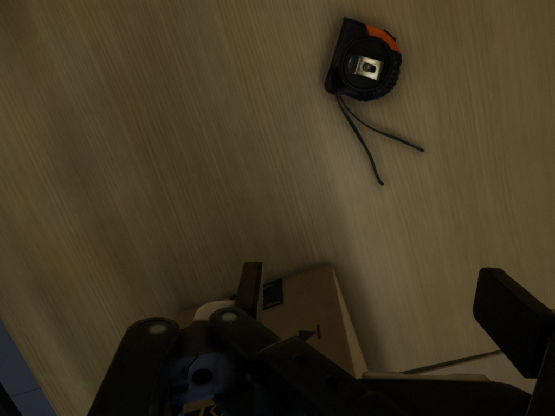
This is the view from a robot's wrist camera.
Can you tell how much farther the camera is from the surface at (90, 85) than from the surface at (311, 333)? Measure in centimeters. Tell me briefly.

Approximately 7.1 centimeters.

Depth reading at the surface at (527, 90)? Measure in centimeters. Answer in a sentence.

I'd estimate 42.8 centimeters.

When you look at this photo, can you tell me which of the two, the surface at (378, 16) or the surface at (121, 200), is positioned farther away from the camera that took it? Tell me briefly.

Farther: the surface at (121, 200)

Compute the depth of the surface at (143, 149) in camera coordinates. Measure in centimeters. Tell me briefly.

Looks like 46.1 centimeters.

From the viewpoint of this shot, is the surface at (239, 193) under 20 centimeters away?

No

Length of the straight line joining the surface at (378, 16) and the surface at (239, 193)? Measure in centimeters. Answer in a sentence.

That's roughly 23.8 centimeters.

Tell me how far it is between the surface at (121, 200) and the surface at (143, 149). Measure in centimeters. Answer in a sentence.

I'd say 6.9 centimeters.

